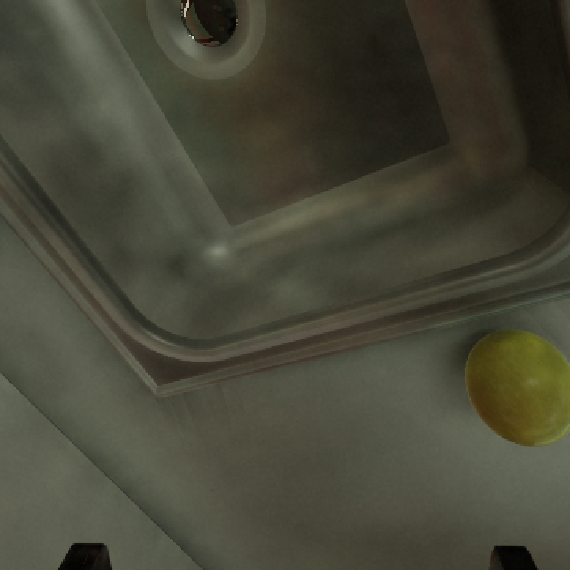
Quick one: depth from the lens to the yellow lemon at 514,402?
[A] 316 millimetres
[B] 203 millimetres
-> B
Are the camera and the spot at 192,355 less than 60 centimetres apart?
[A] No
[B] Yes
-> B
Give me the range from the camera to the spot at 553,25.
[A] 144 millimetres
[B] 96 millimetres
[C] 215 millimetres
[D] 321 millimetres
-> A
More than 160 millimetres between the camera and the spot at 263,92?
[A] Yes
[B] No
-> A
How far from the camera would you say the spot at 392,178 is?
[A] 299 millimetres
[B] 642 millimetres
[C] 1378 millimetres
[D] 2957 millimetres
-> A
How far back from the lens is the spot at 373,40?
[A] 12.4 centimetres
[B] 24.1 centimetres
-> B
